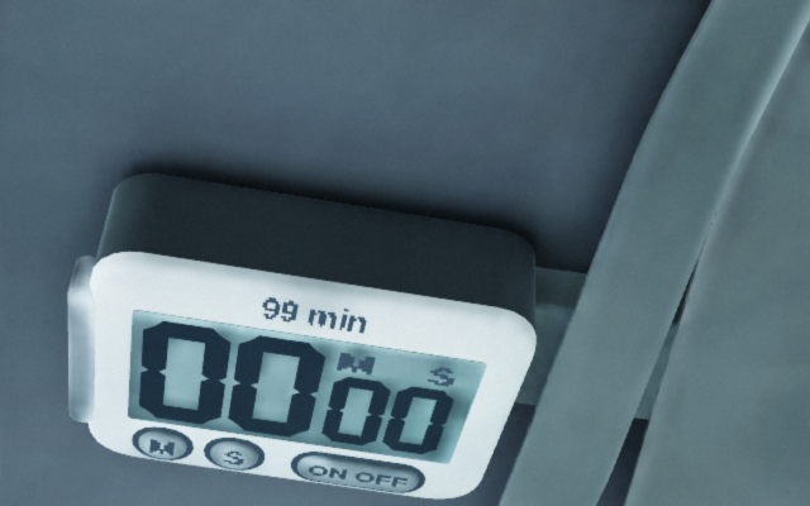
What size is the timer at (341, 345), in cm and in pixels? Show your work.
Physical size ~ 8.2 cm
Edges: (68, 302), (525, 375)
Size in the image = sqrt((525 - 68)**2 + (375 - 302)**2) = 463 px
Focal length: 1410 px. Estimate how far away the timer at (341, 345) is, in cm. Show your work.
Depth = focal length * physical size / size in the image = 1410 * 8.2 / 463 = 25.0 cm
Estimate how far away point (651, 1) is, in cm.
22.2
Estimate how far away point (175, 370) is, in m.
0.261
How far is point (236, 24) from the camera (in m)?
0.231
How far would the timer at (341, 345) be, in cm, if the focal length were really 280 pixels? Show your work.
Depth = focal length * physical size / size in the image = 280 * 8.2 / 463 = 5.0 cm
